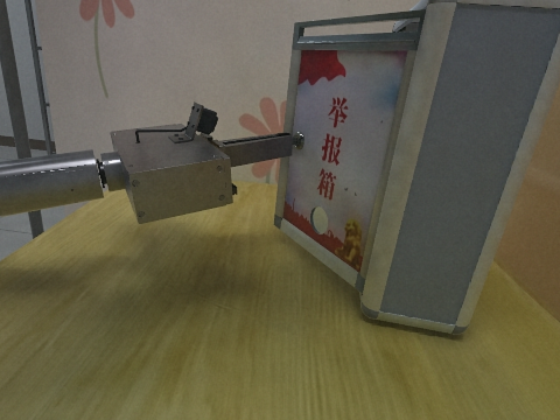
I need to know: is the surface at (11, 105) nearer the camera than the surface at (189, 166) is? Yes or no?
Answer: No
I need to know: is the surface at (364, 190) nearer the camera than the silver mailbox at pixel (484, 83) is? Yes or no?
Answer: No
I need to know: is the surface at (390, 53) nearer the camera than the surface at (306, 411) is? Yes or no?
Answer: No
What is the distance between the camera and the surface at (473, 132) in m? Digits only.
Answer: 0.272
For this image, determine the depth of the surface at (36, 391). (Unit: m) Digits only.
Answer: 0.237
